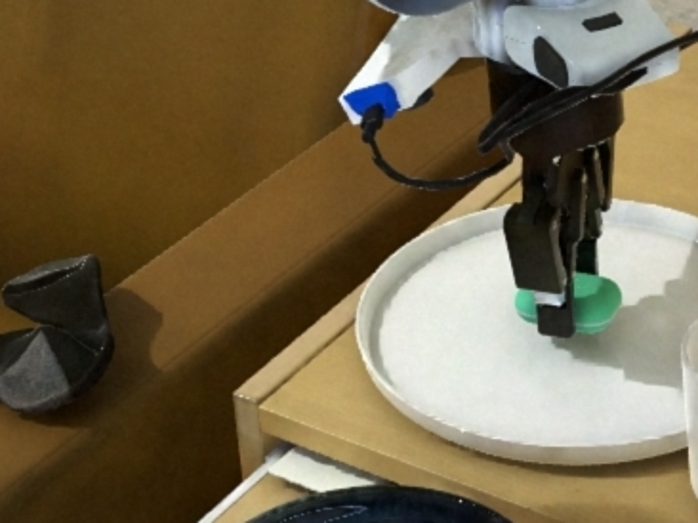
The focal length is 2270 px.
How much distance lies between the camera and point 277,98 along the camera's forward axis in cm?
175.4

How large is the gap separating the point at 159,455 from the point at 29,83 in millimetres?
556

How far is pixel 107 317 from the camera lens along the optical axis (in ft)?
4.679

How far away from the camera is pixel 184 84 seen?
5.920 feet

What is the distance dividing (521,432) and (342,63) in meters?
0.511

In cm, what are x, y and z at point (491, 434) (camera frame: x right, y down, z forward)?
(8.0, 9.7, 128.1)

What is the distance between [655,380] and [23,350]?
0.392 meters

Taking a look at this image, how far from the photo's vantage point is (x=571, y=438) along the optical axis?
1.273m

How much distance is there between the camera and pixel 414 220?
1.625m

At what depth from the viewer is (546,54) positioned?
1.193 m

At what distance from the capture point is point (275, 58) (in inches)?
68.91

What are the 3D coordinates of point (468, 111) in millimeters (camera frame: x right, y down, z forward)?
(89, -112, 1697)

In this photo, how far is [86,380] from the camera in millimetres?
1367

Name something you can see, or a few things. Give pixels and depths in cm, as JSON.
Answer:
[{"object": "mint green earbud case", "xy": [603, 291], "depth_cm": 132.6}]

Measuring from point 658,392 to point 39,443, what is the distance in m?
0.371
